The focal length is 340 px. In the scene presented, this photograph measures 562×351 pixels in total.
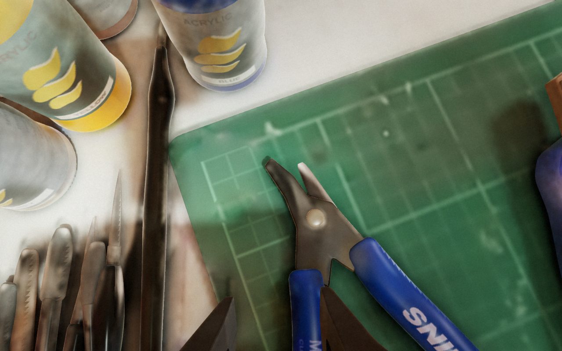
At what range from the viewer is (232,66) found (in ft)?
0.405

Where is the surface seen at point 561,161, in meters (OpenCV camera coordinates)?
(0.101, -0.005, 0.123)

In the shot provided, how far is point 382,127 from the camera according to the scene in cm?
14.0

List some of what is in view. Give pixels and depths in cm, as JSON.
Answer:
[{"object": "blue handled nippers", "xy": [438, 331], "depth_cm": 11.8}]

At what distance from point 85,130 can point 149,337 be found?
83mm

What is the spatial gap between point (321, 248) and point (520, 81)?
11.1 cm

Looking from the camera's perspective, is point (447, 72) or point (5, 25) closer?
point (5, 25)

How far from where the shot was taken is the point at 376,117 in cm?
14.1

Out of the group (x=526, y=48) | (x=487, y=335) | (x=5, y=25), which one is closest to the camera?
(x=5, y=25)

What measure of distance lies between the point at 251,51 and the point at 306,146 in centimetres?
4.2

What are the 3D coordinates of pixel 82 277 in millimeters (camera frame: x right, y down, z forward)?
(-72, 37, 125)

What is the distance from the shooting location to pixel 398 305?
12.0 cm

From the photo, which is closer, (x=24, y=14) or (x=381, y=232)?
(x=24, y=14)

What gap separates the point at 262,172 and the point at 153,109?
50mm

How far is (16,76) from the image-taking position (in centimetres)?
9.4

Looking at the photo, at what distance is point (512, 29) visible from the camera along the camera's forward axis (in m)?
0.149

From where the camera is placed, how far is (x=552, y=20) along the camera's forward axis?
0.150 metres

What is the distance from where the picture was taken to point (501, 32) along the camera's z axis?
14.9 centimetres
